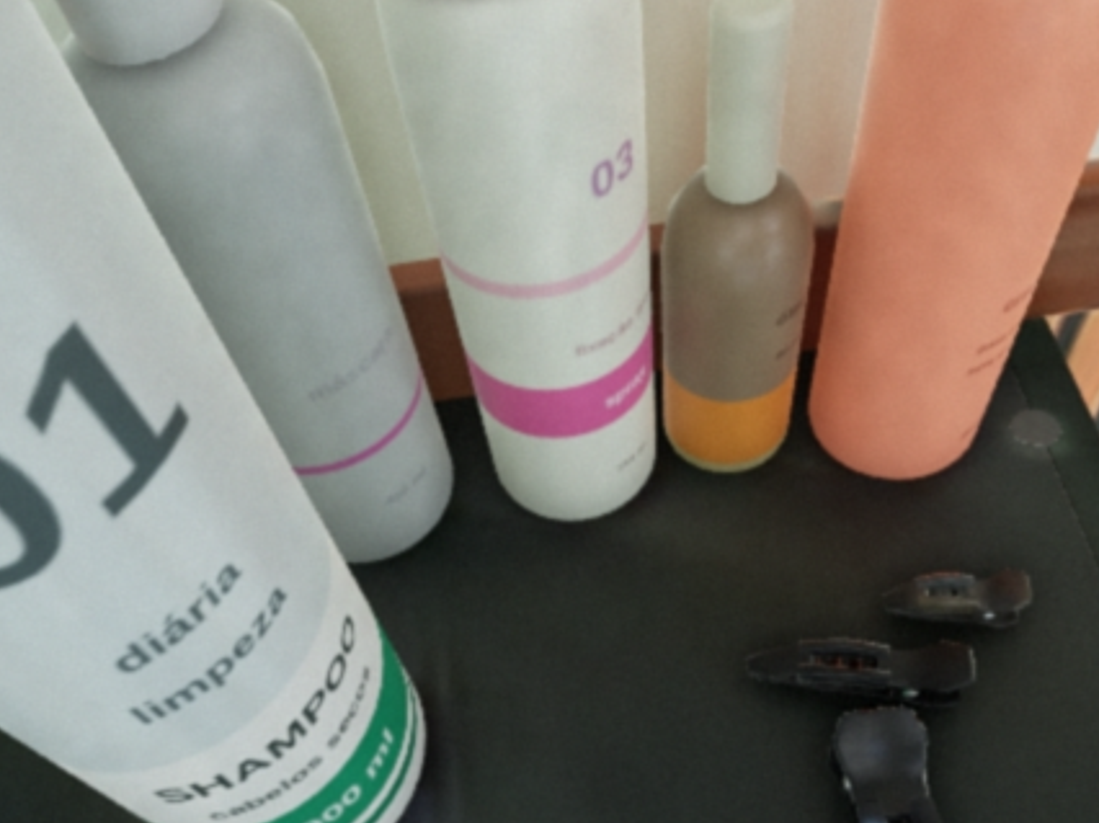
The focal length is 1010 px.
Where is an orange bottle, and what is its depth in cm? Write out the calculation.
Pixel: (940, 215)
Opposite edges: (856, 127), (1070, 198)
Size in the image = sqrt((1070 - 856)**2 + (198 - 127)**2) = 225 px
Real size ~ 4.7 cm
Distance from the camera = focal length * real size / size in the image = 1010 * 4.7 / 225 = 21.1 cm
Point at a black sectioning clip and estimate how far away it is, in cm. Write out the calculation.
Pixel: (806, 664)
Opposite edges: (748, 670), (974, 676)
Size in the image = sqrt((974 - 748)**2 + (676 - 670)**2) = 226 px
Real size ~ 5.4 cm
Distance from the camera = focal length * real size / size in the image = 1010 * 5.4 / 226 = 24.1 cm
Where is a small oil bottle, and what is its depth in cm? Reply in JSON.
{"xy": [726, 383], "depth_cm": 26.7}
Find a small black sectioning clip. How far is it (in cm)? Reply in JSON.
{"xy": [989, 604], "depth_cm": 25.9}
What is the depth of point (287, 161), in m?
0.194
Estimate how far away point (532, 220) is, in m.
0.204
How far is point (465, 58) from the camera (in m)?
0.176
